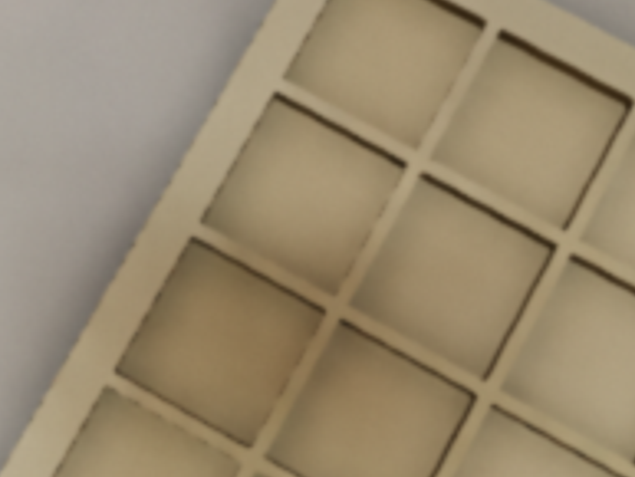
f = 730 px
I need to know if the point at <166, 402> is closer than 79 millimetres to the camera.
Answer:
no
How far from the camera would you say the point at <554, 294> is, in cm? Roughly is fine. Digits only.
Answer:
13
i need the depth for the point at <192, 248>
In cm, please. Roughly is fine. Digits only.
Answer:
13
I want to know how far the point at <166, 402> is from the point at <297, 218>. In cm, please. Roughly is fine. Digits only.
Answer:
4
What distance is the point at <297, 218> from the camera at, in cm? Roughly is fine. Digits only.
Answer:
13
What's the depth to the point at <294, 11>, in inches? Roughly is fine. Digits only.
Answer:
5
